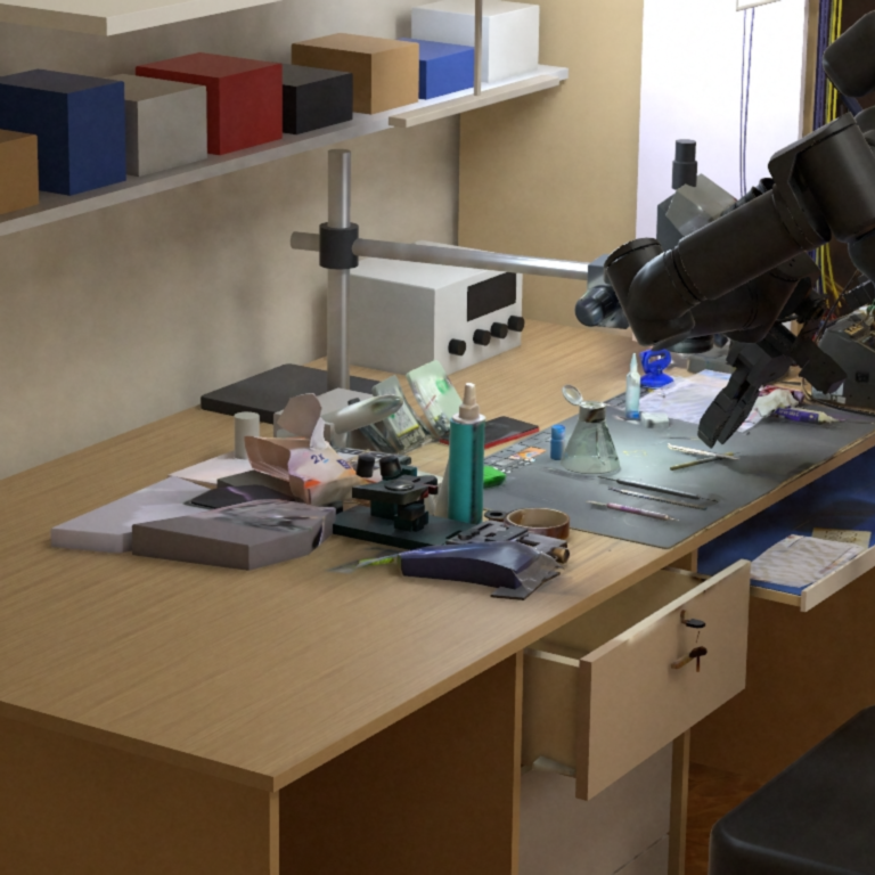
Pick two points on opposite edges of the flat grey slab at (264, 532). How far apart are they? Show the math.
Actual size ≈ 25.1 cm
Opposite edges: (143, 556), (335, 518)
Size in the image = √((335 - 143)² + (556 - 518)²) = 196 px
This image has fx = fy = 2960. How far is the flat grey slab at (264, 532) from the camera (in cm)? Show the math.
Depth = focal length · actual size / size in the image = 2960 · 25.1 / 196 = 379.1 cm
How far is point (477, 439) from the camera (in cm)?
377.8
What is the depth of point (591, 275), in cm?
407.5
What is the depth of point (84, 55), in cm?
397.9
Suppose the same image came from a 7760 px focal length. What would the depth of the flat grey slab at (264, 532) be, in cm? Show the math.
Depth = focal length · actual size / size in the image = 7760 · 25.1 / 196 = 993.8 cm
